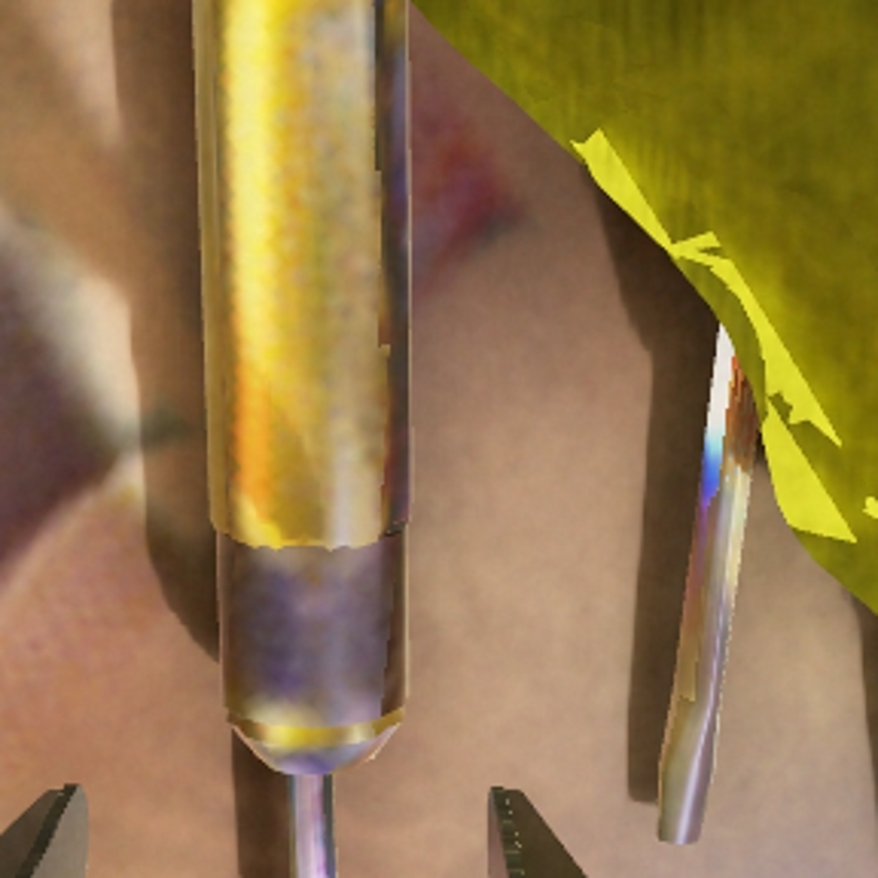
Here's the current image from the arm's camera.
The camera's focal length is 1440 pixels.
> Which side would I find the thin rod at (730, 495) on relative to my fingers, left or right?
right
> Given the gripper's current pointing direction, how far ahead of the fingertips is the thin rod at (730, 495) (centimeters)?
roughly 3.6 centimeters
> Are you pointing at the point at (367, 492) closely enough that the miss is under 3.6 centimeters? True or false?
true
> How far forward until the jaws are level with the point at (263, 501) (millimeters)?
roughly 23 millimeters
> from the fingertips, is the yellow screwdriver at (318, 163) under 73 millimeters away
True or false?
true
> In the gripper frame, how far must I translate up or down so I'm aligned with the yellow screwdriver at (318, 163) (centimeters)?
4.5 centimeters up
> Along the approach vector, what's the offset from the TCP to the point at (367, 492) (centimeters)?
roughly 2.4 centimeters
